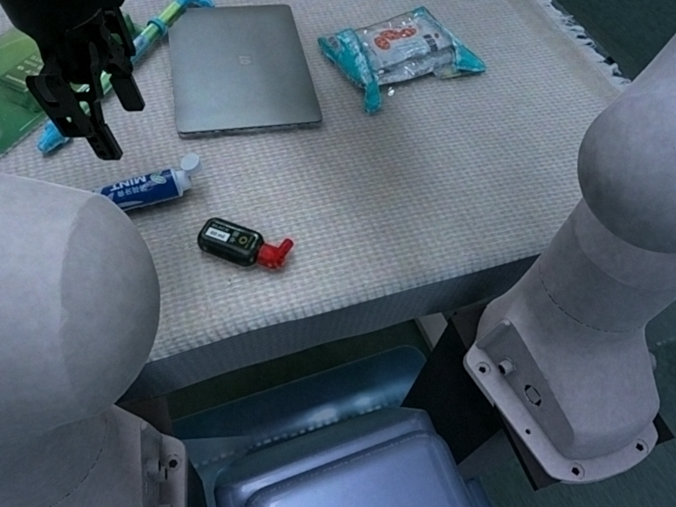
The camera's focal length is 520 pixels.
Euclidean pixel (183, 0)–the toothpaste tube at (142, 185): 420 mm.
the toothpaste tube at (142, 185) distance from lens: 651 mm.
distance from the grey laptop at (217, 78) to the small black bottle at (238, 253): 339 mm.
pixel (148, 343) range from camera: 218 mm.
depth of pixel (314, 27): 942 mm.
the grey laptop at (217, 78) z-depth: 815 mm.
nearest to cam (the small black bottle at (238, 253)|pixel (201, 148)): The small black bottle at (238, 253).
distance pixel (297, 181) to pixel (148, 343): 528 mm.
